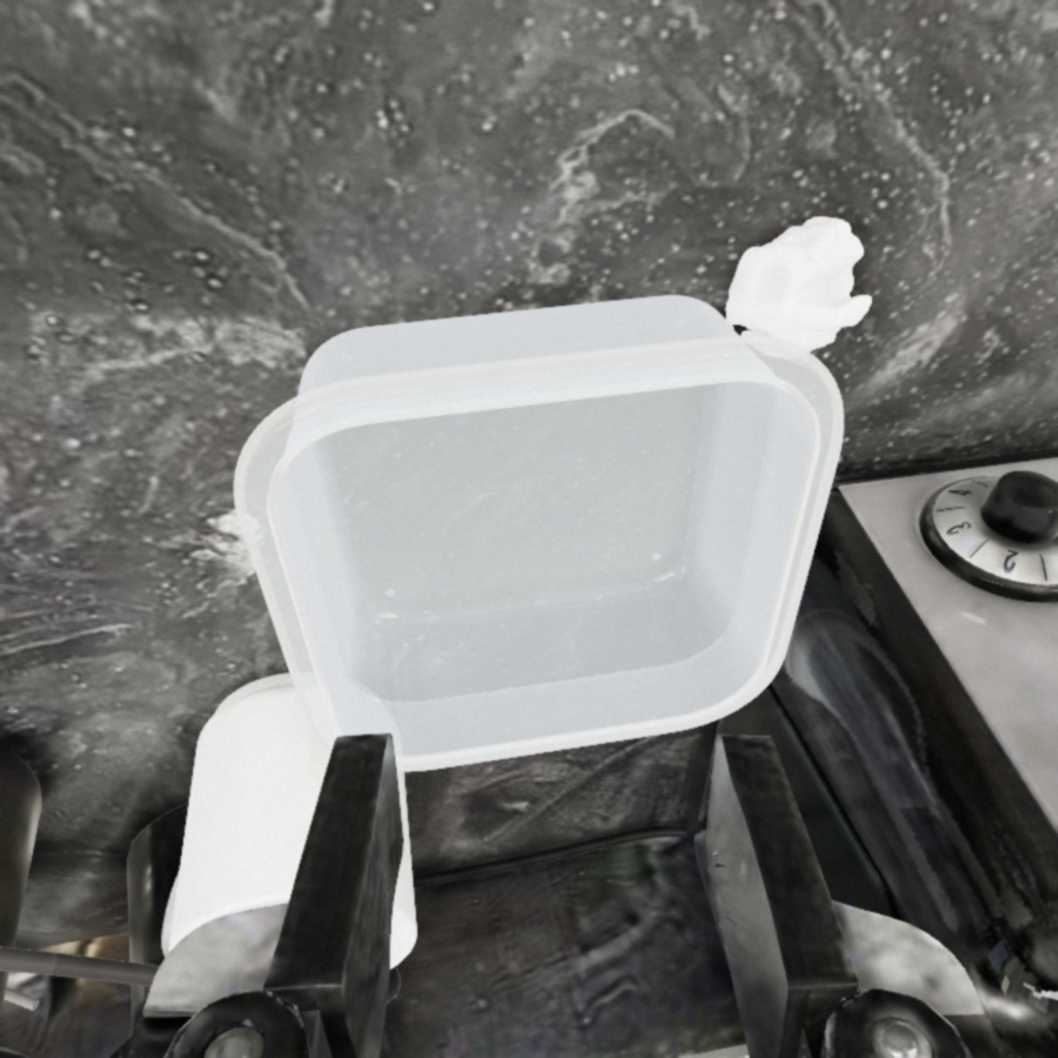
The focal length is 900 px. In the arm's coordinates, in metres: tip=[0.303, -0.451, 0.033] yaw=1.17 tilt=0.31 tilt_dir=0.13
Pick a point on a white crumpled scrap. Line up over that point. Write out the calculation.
White crumpled scrap: at (791, 296)
Spot straight below the gripper: (469, 368)
Error right in the picture: about 0.090 m
Error up in the picture: about -0.010 m, ignoring height (the point only appears above the landing spot because of the viewpoint)
Picture right, in the arm's axes = (cos(yaw), sin(yaw)) = (cos(1.17), sin(1.17)) = (0.390, 0.921)
Picture up, in the arm's axes = (-sin(yaw), cos(yaw)) = (-0.921, 0.390)
Move = error right * picture right + error up * picture up = 0.090 * (0.390, 0.921) + (-0.010) * (-0.921, 0.390) = (0.044, 0.079) m
Goal = tip + move = (0.303, -0.451) + (0.044, 0.079) = (0.347, -0.372) m
Distance to move = sqrt(0.044^2 + 0.079^2) = 0.090 m
Lined up already (within 0.02 m)? 0.090 >= 0.02, so no
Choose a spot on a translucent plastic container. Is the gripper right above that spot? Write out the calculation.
Translucent plastic container: at (672, 464)
Spot straight below the gripper: (469, 368)
Error right in the picture: about 0.070 m
Error up in the picture: about -0.078 m
Picture right, in the arm's axes = (cos(yaw), sin(yaw)) = (cos(1.17), sin(1.17)) = (0.390, 0.921)
Picture up, in the arm's axes = (-sin(yaw), cos(yaw)) = (-0.921, 0.390)
Move = error right * picture right + error up * picture up = 0.070 * (0.390, 0.921) + (-0.078) * (-0.921, 0.390) = (0.099, 0.034) m
Goal = tip + move = (0.303, -0.451) + (0.099, 0.034) = (0.402, -0.417) m
Distance to move = sqrt(0.099^2 + 0.034^2) = 0.105 m
Lined up (within 0.02 m)? 0.105 >= 0.02, so no
